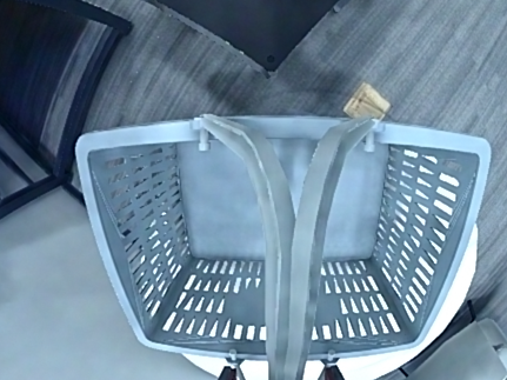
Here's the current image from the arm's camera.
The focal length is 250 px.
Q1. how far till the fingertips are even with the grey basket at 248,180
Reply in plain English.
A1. Estimated 26.0 cm.

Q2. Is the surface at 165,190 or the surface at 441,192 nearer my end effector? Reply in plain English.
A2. The surface at 165,190, it's closer.

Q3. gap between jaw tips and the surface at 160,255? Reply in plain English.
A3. Around 26.1 cm to the surface at 160,255.

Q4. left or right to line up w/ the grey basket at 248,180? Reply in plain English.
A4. Looks like left.

